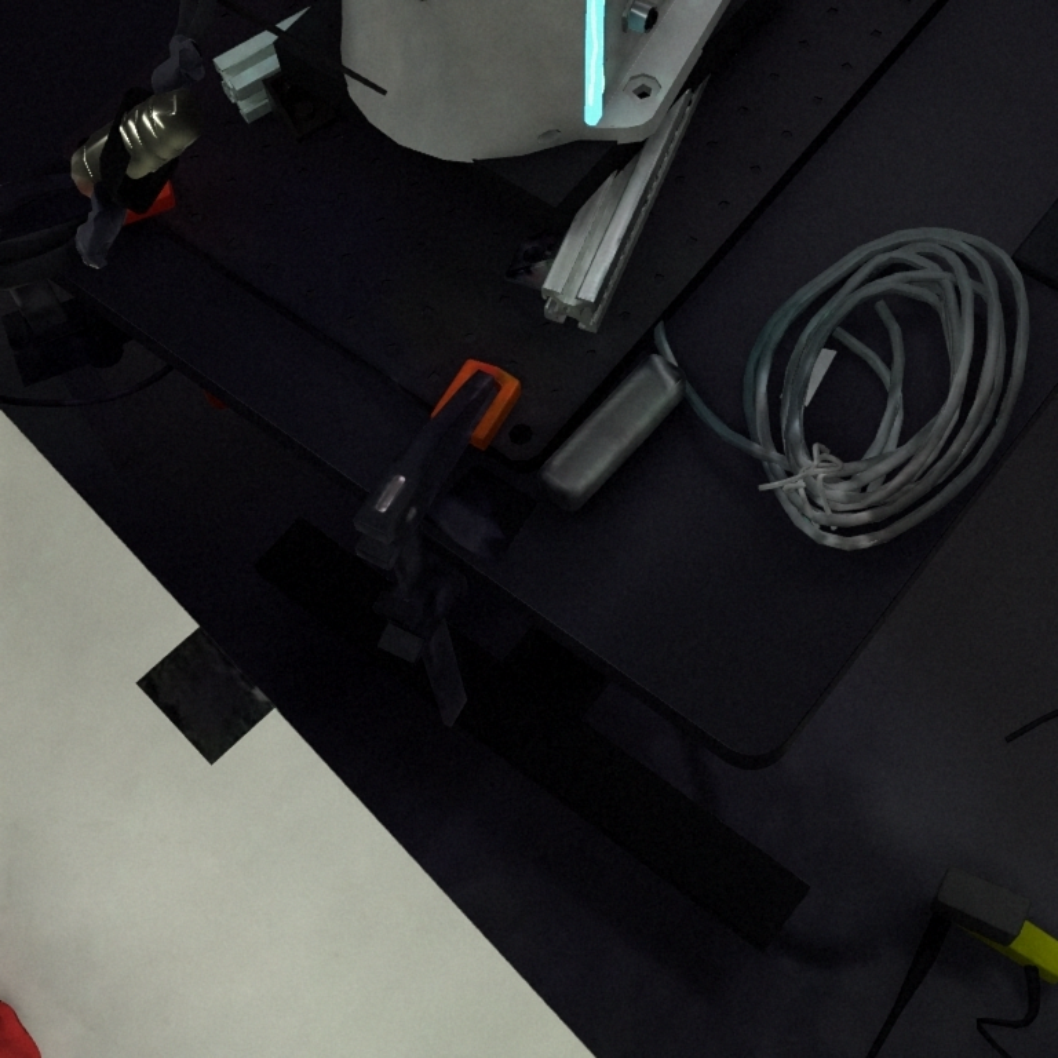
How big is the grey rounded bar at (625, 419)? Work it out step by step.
Physical span ≈ 8.2 cm
Edges: (549, 499), (676, 366)
Span in the image = √((676 - 549)² + (499 - 366)²) = 184 px
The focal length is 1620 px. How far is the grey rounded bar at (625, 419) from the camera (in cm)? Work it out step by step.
Distance = focal length · physical span / span in the image = 1620 · 8.2 / 184 = 72.2 cm
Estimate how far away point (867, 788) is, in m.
1.427
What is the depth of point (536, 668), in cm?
140.7
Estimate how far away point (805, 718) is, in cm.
66.5
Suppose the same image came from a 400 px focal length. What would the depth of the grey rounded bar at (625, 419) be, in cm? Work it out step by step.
Distance = focal length · physical span / span in the image = 400 · 8.2 / 184 = 17.8 cm
